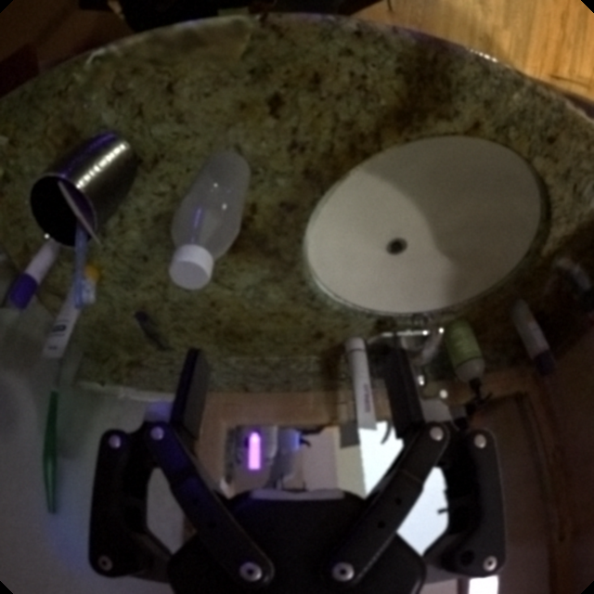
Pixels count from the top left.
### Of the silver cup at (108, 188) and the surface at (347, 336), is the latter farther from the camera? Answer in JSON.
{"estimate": true}

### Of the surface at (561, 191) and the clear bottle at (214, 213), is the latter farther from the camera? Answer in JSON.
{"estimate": false}

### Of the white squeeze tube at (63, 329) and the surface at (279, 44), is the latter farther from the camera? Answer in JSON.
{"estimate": false}

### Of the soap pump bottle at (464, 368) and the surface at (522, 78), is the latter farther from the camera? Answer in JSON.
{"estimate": false}

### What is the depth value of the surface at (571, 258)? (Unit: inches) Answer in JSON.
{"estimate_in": 14.7}

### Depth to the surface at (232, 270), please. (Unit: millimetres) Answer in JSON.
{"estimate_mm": 384}

